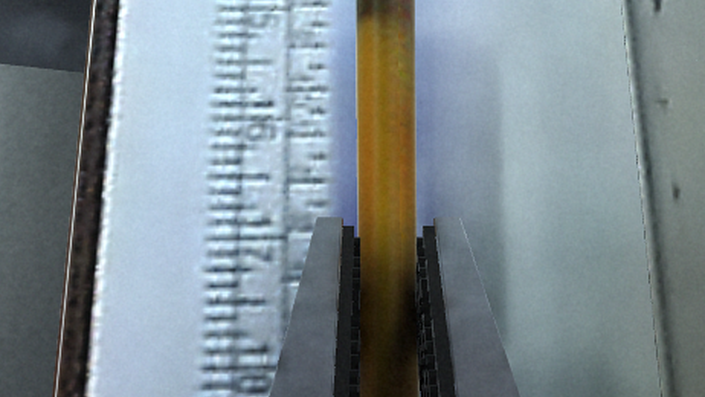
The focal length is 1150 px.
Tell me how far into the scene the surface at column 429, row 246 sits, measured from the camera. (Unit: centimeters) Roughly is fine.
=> Roughly 19 centimeters.
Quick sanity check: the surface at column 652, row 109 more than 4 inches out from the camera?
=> yes
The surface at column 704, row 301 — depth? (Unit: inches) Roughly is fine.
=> The depth is 8 inches.
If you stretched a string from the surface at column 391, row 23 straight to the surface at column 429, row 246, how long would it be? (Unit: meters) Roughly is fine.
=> Estimated: 0.05 meters.
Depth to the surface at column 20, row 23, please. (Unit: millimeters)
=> Roughly 1113 millimeters from the viewpoint.
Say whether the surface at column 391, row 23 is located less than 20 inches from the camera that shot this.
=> yes
